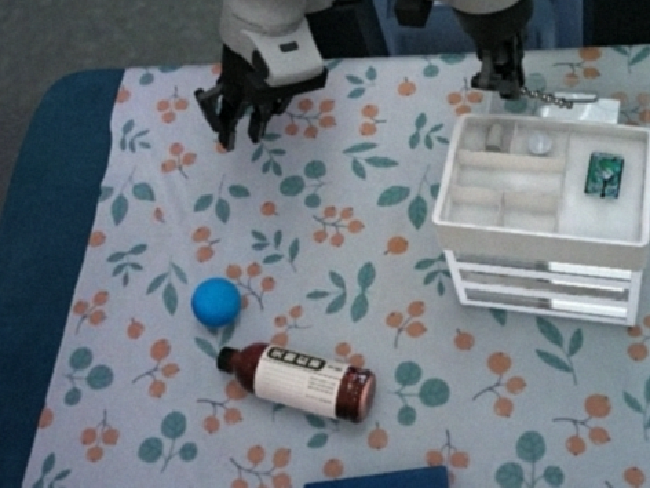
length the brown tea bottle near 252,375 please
Around 184 mm long.
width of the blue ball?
Roughly 62 mm.
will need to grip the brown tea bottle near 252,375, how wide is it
Close to 63 mm.
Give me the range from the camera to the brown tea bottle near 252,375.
About 1129 mm from the camera.
